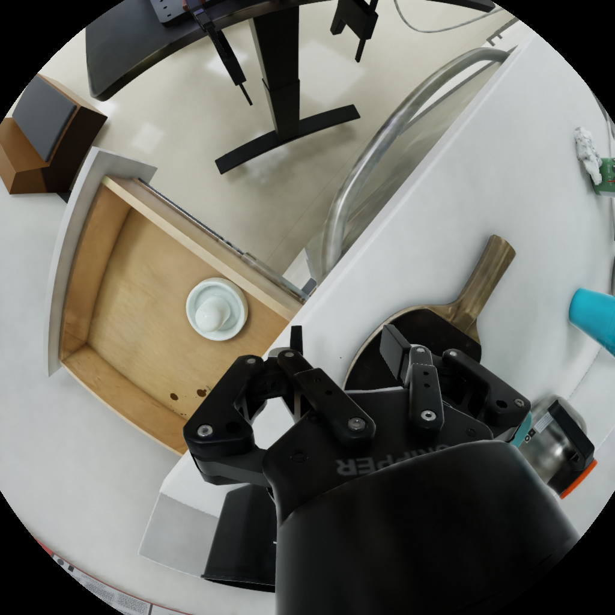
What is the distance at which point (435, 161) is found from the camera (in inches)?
6.85

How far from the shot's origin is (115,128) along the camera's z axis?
765mm

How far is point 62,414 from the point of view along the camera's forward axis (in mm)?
294

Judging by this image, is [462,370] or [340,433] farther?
[462,370]

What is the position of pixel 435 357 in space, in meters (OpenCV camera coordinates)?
(0.072, 0.028, 0.124)

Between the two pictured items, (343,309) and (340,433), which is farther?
(343,309)

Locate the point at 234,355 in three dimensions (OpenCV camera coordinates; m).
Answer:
(-0.128, 0.084, 0.415)

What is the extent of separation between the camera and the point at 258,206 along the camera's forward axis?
97.4 centimetres

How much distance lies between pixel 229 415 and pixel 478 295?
226 mm

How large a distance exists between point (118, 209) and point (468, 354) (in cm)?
52.3

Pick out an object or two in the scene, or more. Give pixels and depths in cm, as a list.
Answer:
- pale round container (222, 305): 35.2 cm

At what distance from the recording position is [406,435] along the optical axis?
0.230 ft

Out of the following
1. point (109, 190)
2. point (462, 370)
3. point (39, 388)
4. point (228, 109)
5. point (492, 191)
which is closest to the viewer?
point (462, 370)

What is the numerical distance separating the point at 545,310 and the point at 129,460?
0.773 meters

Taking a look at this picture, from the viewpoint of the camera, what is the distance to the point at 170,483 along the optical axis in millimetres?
316

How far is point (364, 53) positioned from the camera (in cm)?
71.2

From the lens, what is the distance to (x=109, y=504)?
0.781 feet

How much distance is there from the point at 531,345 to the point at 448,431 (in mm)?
321
